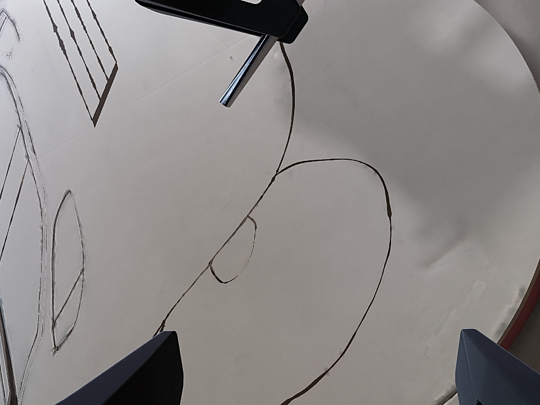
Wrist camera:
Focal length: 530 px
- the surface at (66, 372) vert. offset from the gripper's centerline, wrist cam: Down by 23.6 centimetres.
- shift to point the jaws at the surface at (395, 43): Right by 4.5 centimetres, up by 2.6 centimetres.
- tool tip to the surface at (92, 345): 36.5 centimetres.
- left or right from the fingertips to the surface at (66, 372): Left.
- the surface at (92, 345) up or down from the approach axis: Down.
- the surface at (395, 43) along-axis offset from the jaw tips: 23.7 centimetres.
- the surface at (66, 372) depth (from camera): 43.2 centimetres.
